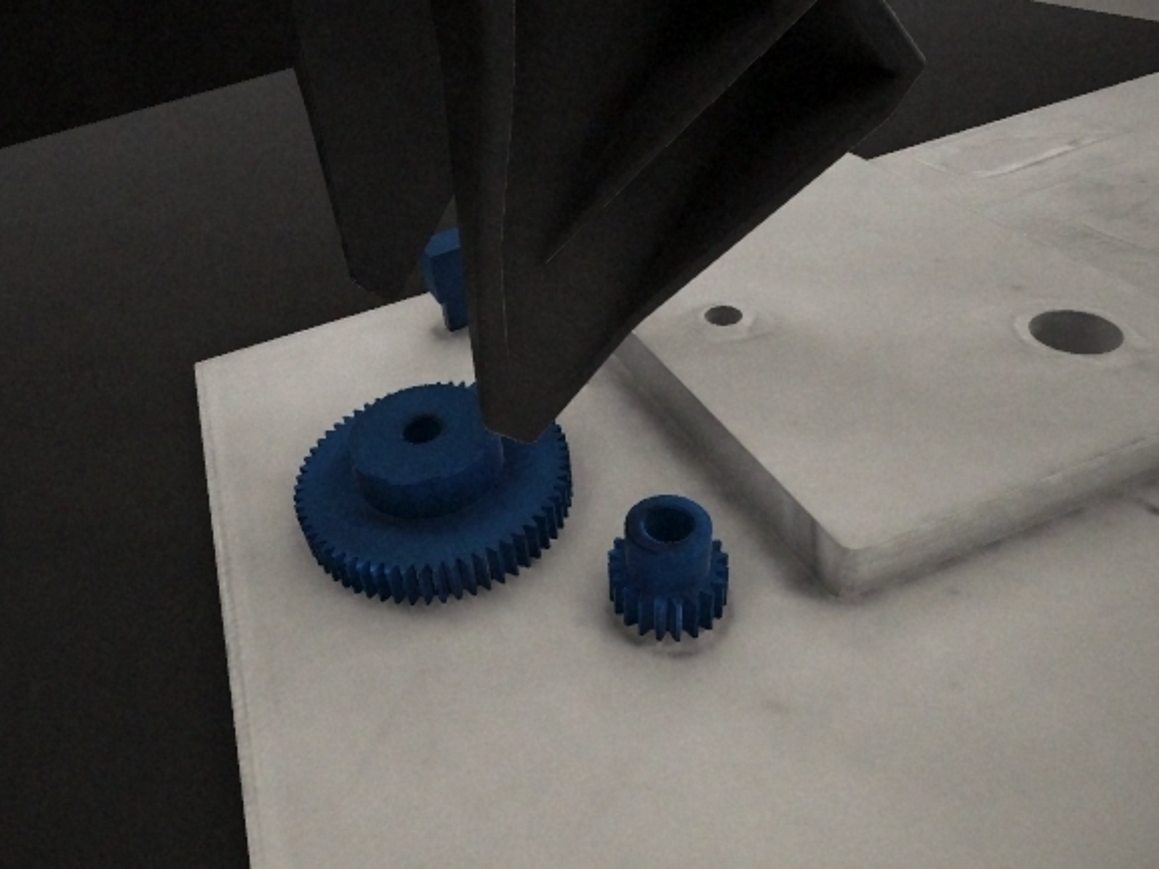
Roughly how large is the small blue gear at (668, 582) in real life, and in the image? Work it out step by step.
Actual span: about 2.5 cm
Edge pixels: (668, 494), (668, 631)
Span in the image = 631 - 494 = 137 px
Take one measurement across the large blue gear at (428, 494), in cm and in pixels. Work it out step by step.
Actual span: about 6.0 cm
Edge pixels: (295, 512), (571, 475)
Span in the image = sqrt((571 - 295)^2 + (512 - 475)^2) = 278 px
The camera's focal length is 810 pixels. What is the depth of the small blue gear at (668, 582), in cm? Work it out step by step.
Distance = focal length * actual span / span in the image = 810 * 2.5 / 137 = 14.8 cm
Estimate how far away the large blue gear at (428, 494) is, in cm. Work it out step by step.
Distance = focal length * actual span / span in the image = 810 * 6.0 / 278 = 17.5 cm
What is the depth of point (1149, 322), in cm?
17.6
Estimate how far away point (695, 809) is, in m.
0.126
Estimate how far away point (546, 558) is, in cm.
16.9
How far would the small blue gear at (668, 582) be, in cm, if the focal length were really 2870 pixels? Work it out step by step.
Distance = focal length * actual span / span in the image = 2870 * 2.5 / 137 = 52.4 cm
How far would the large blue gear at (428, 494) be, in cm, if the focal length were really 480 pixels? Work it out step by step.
Distance = focal length * actual span / span in the image = 480 * 6.0 / 278 = 10.4 cm
